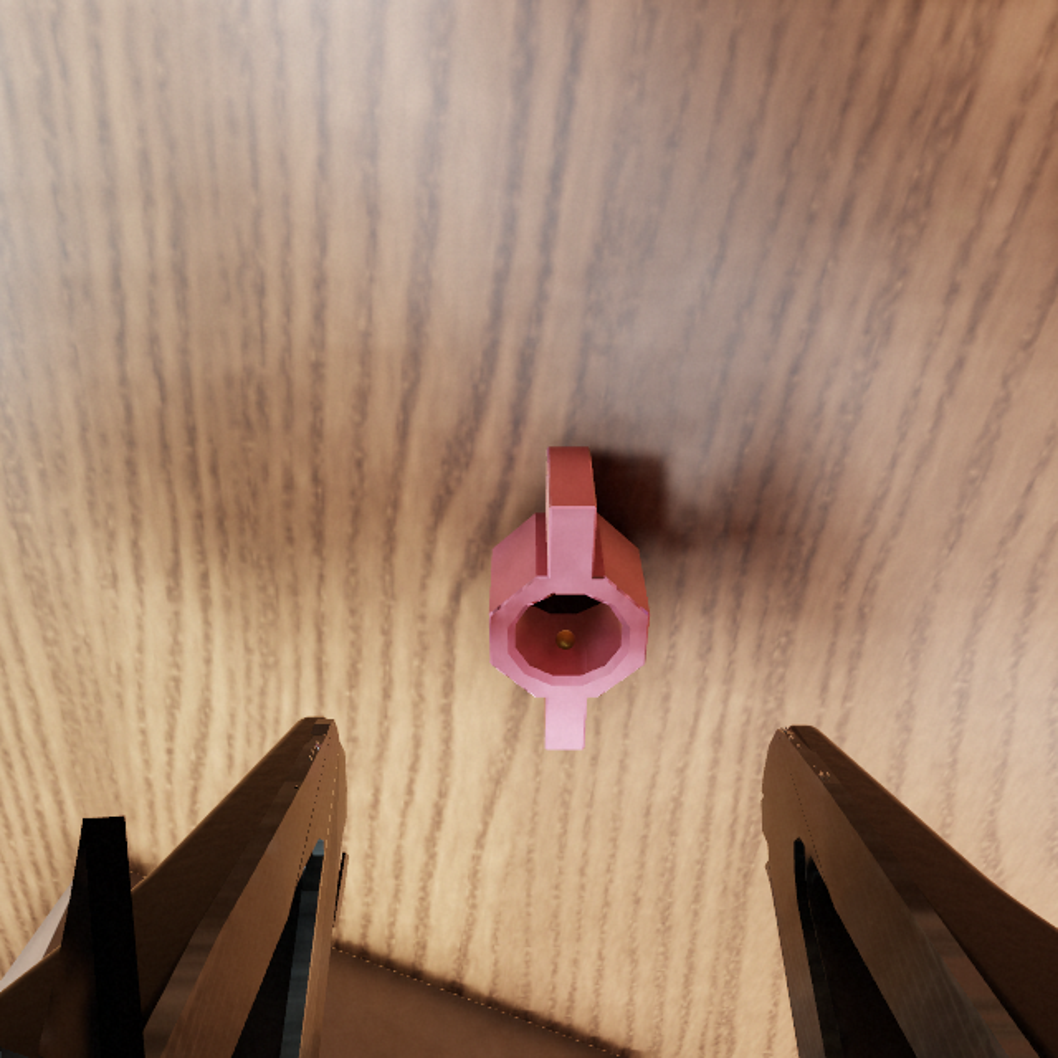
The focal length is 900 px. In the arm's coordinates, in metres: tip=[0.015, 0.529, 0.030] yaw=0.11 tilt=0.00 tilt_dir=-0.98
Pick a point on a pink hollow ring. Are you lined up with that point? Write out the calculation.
Pink hollow ring: pixel (576, 671)
Where the gripper would land: (550, 576)
Gap right in the picture ≈ 0.004 m
Gap up in the picture ≈ -0.007 m
Picture right, in the arm's axes = (cos(yaw), sin(yaw)) = (cos(0.11), sin(0.11)) = (0.994, 0.110)
Picture up, in the arm's axes = (-sin(yaw), cos(yaw)) = (-0.110, 0.994)
Move = gap right × picture right + gap up × picture up = 0.004 × (0.994, 0.110) + (-0.007) × (-0.110, 0.994) = (0.005, -0.007) m
Target = tip + move = (0.015, 0.529) + (0.005, -0.007) = (0.020, 0.522) m
Length of the move = √(0.005² + (-0.007)²) = 0.009 m
Lined up (within 0.02 m)? 0.009 < 0.02, so yes
